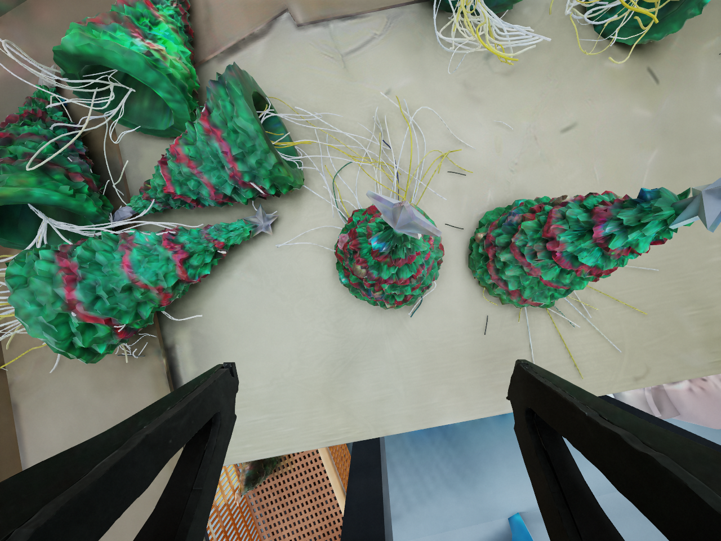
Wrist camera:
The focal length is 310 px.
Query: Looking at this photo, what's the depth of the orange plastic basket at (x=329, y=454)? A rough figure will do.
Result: 72 cm.
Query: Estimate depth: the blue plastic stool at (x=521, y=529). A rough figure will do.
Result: 91 cm.
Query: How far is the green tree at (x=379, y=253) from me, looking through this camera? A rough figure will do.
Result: 17 cm.
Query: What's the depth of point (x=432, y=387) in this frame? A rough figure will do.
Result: 30 cm.
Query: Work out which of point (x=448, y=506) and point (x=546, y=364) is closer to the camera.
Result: Point (x=546, y=364).
